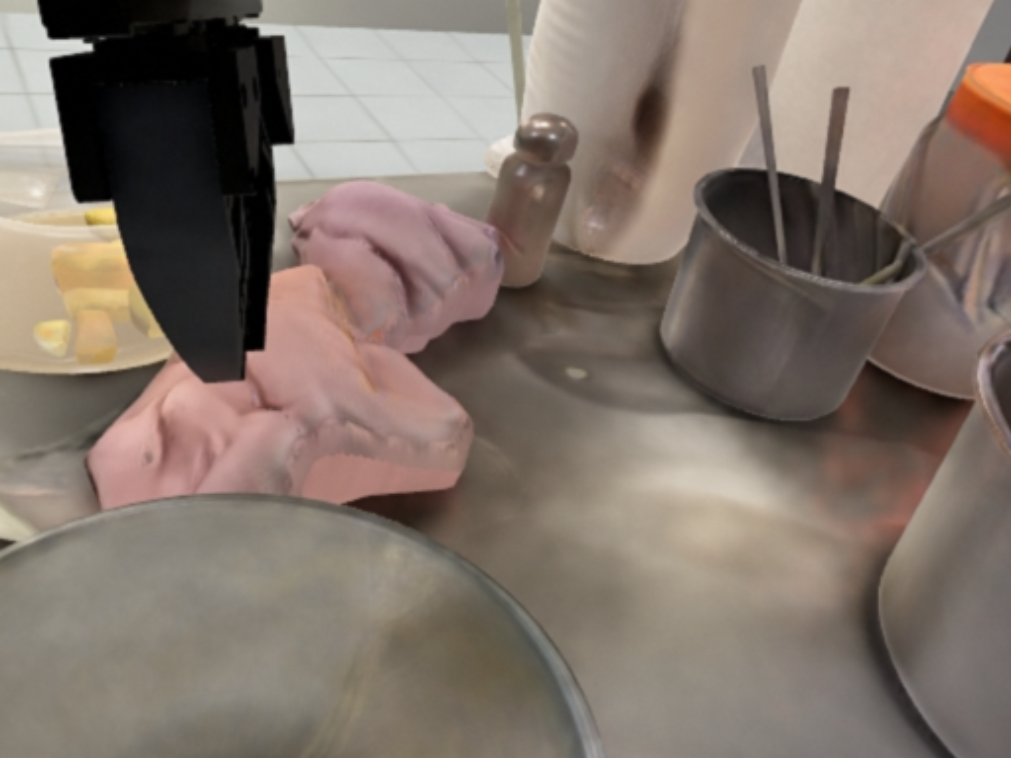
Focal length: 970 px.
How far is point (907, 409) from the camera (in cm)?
52.6
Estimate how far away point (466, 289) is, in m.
0.47
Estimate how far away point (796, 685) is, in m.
0.35
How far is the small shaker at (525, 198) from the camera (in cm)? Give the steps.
Actual size ≈ 3.8 cm
Edges: (494, 188), (560, 210)
Apparent size = √((560 - 494)² + (210 - 188)²) = 70 px
Depth = focal length × actual size / apparent size = 970 × 3.8 / 70 = 52.7 cm
